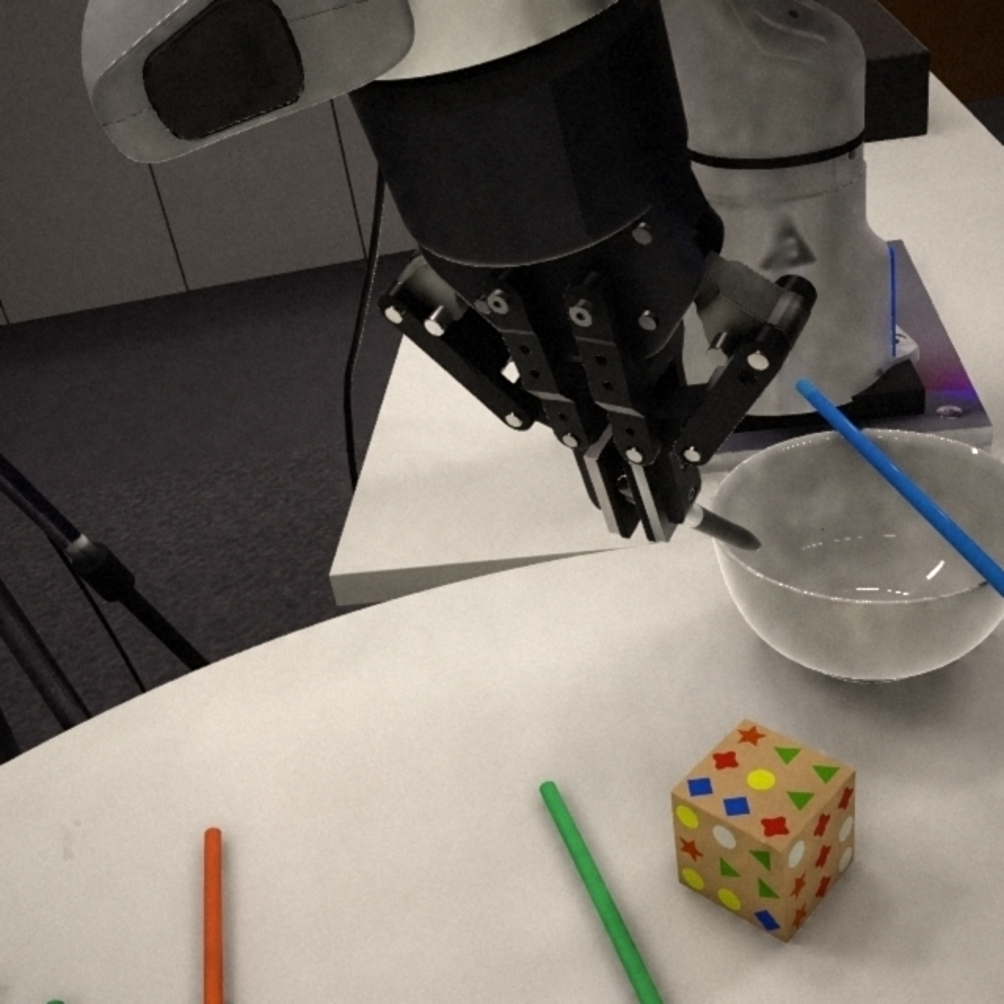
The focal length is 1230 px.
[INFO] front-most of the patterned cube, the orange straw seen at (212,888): patterned cube
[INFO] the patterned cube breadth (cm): 8.0
